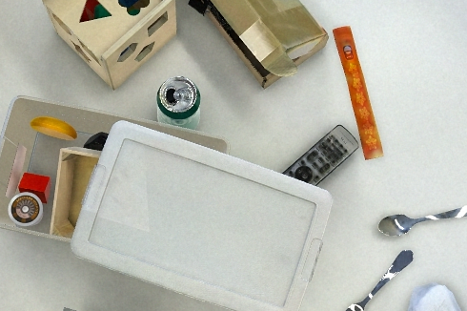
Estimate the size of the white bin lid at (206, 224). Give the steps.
Real size ≈ 33.9 cm
Edge pixels: (87, 184), (317, 262)
Size in the image = √((317 − 87)² + (262 − 184)²) = 243 px
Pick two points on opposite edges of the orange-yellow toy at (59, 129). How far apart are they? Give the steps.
Real size ≈ 6.9 cm
Edge pixels: (32, 120), (77, 135)
Size in the image = √((77 − 32)² + (135 − 120)²) = 47 px
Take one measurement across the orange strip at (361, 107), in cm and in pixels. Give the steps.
Real size ≈ 22.1 cm
Edge pixels: (341, 26), (374, 158)
Size in the image = √((374 − 341)² + (158 − 26)²) = 136 px
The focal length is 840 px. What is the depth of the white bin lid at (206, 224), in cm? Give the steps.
Distance from the camera = focal length × real size / size in the image = 840 × 33.9 / 243 = 117.2 cm
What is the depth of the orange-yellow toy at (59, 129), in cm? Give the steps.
Distance from the camera = focal length × real size / size in the image = 840 × 6.9 / 47 = 123.3 cm
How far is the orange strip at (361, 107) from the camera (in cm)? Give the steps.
Distance from the camera = focal length × real size / size in the image = 840 × 22.1 / 136 = 136.5 cm
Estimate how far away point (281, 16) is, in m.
1.263
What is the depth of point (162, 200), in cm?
117.9
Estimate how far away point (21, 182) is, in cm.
126.4
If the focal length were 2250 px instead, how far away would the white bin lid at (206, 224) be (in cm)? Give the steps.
Distance from the camera = focal length × real size / size in the image = 2250 × 33.9 / 243 = 313.9 cm
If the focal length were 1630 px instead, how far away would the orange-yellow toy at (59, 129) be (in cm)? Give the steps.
Distance from the camera = focal length × real size / size in the image = 1630 × 6.9 / 47 = 239.3 cm
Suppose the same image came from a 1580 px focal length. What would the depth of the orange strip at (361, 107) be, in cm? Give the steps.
Distance from the camera = focal length × real size / size in the image = 1580 × 22.1 / 136 = 256.8 cm
